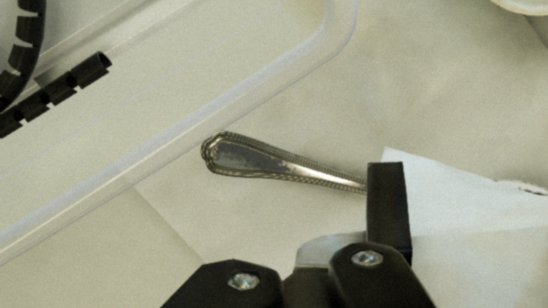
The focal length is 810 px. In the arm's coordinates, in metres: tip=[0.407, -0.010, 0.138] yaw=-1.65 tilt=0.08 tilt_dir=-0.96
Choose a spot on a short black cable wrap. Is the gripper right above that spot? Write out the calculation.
Short black cable wrap: pixel (86, 71)
Where the gripper would land: (402, 33)
Gap right in the image ≈ -0.127 m
Gap up in the image ≈ -0.012 m
Image right, in the arm's axes = (cos(yaw), sin(yaw)) = (cos(-1.65), sin(-1.65)) = (-0.079, -0.997)
Image up, in the arm's axes = (-sin(yaw), cos(yaw)) = (0.997, -0.079)
Move = gap right × image right + gap up × image up = -0.127 × (-0.079, -0.997) + (-0.012) × (0.997, -0.079) = (-0.002, 0.128) m
Target = tip + move = (0.407, -0.010) + (-0.002, 0.128) = (0.405, 0.118) m
Length of the move = √((-0.002)² + 0.128²) = 0.128 m
Lined up (within 0.02 m)? 0.128 ≥ 0.02, so no
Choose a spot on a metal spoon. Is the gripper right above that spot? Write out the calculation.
Metal spoon: pixel (267, 162)
Where the gripper would land: (402, 33)
Gap right in the image ≈ -0.057 m
Gap up in the image ≈ -0.056 m
Image right, in the arm's axes = (cos(yaw), sin(yaw)) = (cos(-1.65), sin(-1.65)) = (-0.079, -0.997)
Image up, in the arm's axes = (-sin(yaw), cos(yaw)) = (0.997, -0.079)
Move = gap right × image right + gap up × image up = -0.057 × (-0.079, -0.997) + (-0.056) × (0.997, -0.079) = (-0.051, 0.061) m
Target = tip + move = (0.407, -0.010) + (-0.051, 0.061) = (0.356, 0.051) m
Length of the move = √((-0.051)² + 0.061²) = 0.080 m
Lined up (within 0.02 m)? 0.080 ≥ 0.02, so no
